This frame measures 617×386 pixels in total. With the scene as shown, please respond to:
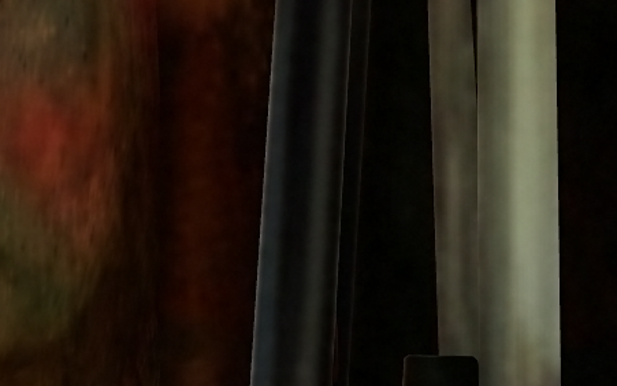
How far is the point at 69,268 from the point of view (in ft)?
0.356

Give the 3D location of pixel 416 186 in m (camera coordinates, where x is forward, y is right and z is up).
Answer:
(0.718, 0.067, 0.004)

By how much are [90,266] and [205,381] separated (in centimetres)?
3.4

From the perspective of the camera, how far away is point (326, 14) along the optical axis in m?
0.092

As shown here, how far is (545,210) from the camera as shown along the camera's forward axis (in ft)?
0.330

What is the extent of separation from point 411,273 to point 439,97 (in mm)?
619

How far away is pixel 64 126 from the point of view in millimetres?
109

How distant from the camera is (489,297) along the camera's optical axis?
0.101m

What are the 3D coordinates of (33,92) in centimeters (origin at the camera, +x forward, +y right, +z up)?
(10.9, -2.5, 0.9)

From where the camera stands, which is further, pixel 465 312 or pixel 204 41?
pixel 465 312

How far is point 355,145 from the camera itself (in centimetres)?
17.4

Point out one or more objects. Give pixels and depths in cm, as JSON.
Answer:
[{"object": "empty white hanger", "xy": [502, 230], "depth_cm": 10.1}]

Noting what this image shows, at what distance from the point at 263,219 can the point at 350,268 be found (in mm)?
72

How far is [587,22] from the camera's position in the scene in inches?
7.91

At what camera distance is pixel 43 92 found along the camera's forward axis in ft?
0.358

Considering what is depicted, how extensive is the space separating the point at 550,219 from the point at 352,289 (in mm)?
62

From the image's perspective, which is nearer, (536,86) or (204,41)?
(536,86)

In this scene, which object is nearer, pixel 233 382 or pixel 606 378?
pixel 606 378
